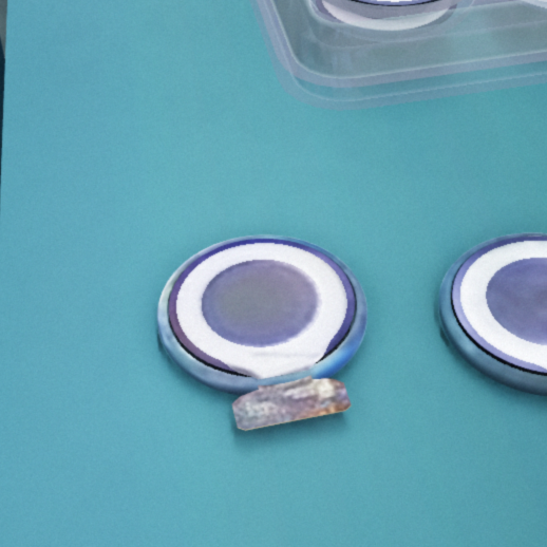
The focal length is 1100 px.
camera range to the blue-grey ring seen at (485,360) = 246 millimeters.
point-to-point distance the blue-grey ring seen at (485,360)–the white rimmed disc seen at (530,286) = 25 millimeters.
point (194,293) observed depth = 262 millimeters.
depth to the white rimmed disc seen at (530,286) = 260 millimeters.
